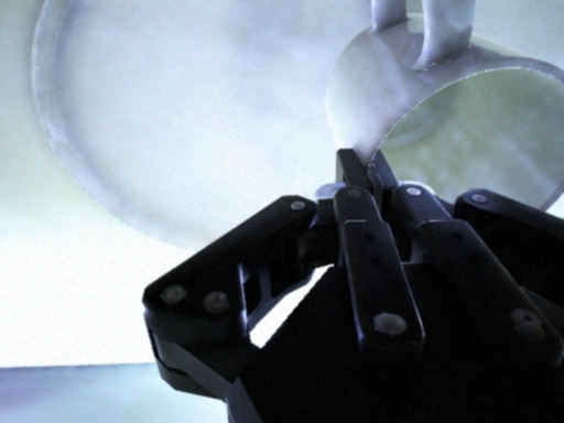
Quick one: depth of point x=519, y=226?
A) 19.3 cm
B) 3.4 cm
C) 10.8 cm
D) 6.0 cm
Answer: C
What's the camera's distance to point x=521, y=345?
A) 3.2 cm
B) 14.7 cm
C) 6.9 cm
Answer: C
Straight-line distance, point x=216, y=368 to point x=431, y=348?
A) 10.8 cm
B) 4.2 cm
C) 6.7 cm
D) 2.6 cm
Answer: B
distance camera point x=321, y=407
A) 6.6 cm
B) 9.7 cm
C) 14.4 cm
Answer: A
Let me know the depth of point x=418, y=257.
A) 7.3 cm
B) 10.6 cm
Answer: B
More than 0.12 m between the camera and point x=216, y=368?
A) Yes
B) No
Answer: B
